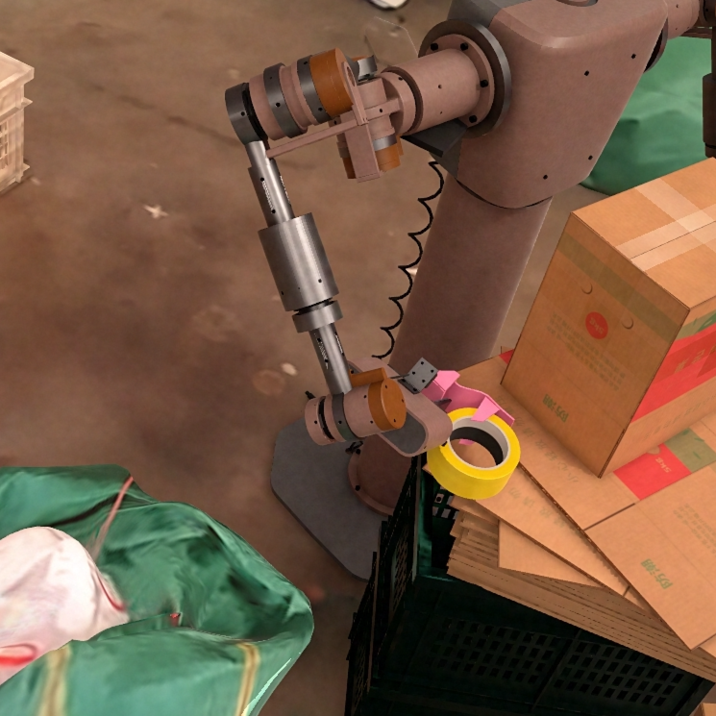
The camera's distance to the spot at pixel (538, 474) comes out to 1.55 meters.
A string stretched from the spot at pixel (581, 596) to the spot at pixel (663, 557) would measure 0.12 meters.
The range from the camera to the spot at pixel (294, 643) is 1.28 meters.
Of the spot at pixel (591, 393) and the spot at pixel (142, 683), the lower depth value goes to the spot at pixel (142, 683).
